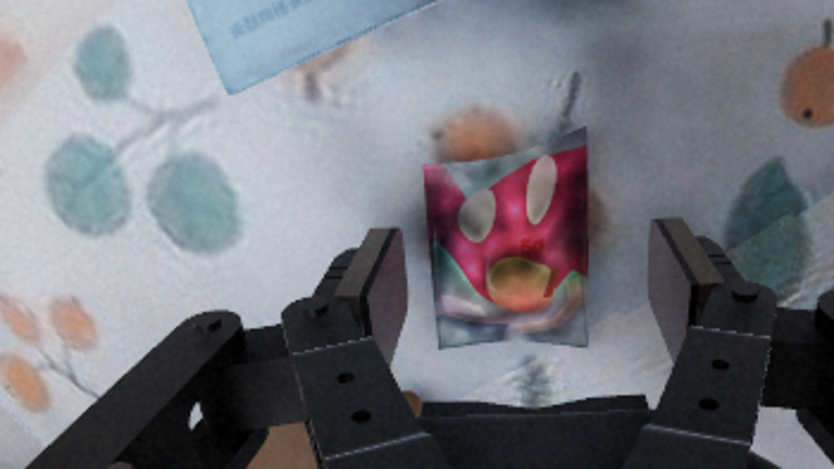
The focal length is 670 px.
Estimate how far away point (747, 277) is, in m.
0.18
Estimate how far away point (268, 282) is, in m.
0.19
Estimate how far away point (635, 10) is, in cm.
16.2
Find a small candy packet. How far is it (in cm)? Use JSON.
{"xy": [499, 255], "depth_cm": 17.0}
